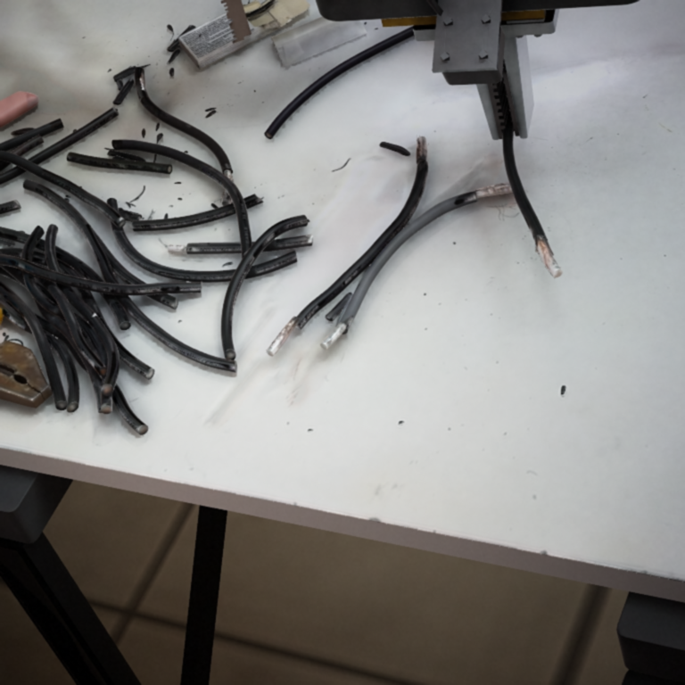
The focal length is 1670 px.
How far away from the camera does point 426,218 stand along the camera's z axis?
76.9 cm

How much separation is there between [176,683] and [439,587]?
0.846 ft

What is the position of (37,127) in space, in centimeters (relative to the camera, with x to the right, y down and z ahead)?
(-16.2, -11.4, 88.9)

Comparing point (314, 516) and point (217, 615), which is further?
point (217, 615)

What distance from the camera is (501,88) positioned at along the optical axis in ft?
2.47

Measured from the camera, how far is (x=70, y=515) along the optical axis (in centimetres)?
170.5

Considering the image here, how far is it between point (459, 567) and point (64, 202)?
2.611 feet

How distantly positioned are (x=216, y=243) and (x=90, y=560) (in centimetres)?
92.6

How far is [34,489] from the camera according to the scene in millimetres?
749

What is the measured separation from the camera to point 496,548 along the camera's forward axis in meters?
0.65

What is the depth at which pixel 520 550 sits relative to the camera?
641mm

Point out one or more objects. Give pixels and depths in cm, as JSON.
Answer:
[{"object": "open cardboard box", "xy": [212, 42], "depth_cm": 89.8}]

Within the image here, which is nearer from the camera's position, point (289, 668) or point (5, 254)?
point (5, 254)

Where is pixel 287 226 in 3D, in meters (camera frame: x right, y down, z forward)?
(-0.026, -0.054, 0.783)

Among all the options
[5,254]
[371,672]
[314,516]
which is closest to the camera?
[314,516]

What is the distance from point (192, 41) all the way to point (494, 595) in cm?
75.9

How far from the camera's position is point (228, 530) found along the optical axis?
1.64m

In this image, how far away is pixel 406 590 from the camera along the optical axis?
5.058ft
